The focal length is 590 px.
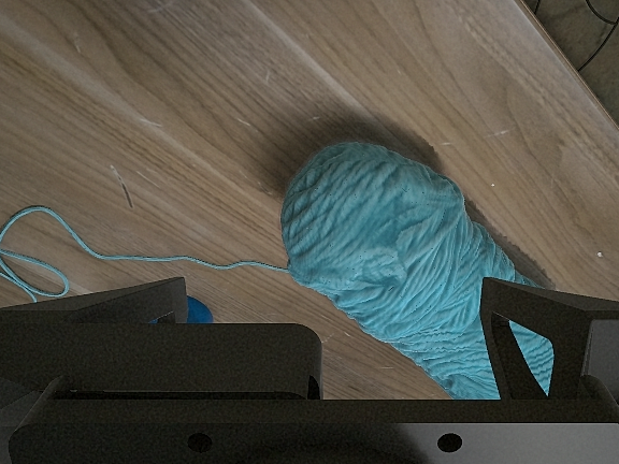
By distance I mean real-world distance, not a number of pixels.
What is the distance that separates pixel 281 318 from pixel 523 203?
22.7cm

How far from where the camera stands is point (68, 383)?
0.106 meters

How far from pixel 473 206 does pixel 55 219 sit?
309mm

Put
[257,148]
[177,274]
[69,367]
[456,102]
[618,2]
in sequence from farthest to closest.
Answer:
[618,2], [177,274], [257,148], [456,102], [69,367]

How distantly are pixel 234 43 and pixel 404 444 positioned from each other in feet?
0.980

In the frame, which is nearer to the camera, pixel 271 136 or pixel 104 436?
pixel 104 436

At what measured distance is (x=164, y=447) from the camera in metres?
0.096

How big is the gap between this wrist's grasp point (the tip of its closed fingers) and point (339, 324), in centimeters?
32.9

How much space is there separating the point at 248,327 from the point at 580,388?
63 mm

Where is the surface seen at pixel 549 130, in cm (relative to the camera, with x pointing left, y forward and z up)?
(-15.8, 37.9, 6.7)

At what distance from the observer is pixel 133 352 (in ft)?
0.375

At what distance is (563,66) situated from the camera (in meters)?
0.349

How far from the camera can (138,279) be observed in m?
0.490

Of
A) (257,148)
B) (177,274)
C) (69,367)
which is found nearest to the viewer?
(69,367)

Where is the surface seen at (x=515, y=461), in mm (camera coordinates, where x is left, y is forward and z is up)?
(-33, 94, -37)

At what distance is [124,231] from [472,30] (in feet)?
0.939

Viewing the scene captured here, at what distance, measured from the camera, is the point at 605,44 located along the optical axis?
1228 mm

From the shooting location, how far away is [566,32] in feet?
3.985

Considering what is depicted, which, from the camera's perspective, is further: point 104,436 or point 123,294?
point 123,294

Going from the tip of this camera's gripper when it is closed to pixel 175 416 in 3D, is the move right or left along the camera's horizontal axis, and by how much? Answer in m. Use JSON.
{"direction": "left", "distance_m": 0.030}

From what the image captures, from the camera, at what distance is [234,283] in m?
0.489

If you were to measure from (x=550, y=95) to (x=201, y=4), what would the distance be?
21.7cm

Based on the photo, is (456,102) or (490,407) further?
(456,102)

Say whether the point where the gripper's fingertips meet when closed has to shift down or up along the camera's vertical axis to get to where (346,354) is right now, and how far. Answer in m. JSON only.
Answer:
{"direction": "down", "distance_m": 0.094}

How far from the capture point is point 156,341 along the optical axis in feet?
0.381

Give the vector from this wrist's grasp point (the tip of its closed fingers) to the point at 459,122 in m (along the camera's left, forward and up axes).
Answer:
(-0.089, 0.179, 0.092)

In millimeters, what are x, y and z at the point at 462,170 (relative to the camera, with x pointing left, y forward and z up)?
(-106, 403, 43)
